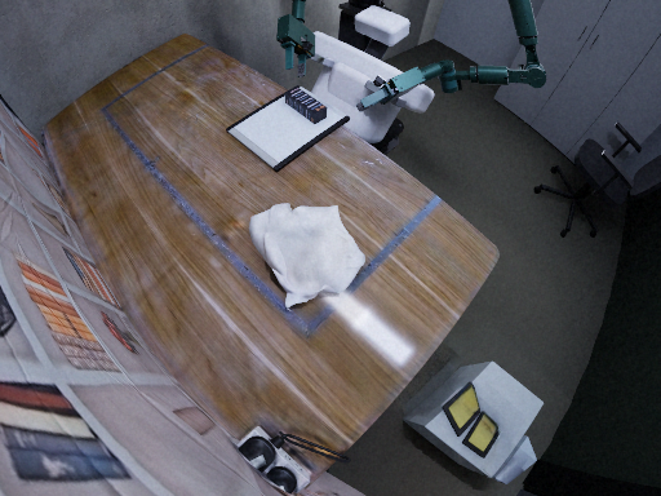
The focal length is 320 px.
1. Compute the depth difference, pixel (347, 35) minus the black box at (304, 98). (Unit: meters) Digits only.
0.220
2. distance camera the white cloth at (307, 261)
(Unit: meters) Digits only.
0.647
3. What's the camera's distance to the rectangular panel at (285, 129)? (Unit: meters) Digits only.
0.804
4. What's the distance to pixel (488, 470) from the camera position? (Unit: meters) Digits only.
0.939
5. dist the black box at (304, 98) to the rectangular panel at (285, 129)? (Unit: meters) Digits only.
0.106
6. How far is pixel (266, 159) from me, looking through this camera? (Unit: meters) Digits only.
0.757
7. How far is pixel (567, 384) from where the picture was taken? (Unit: meters) Digits only.
1.377
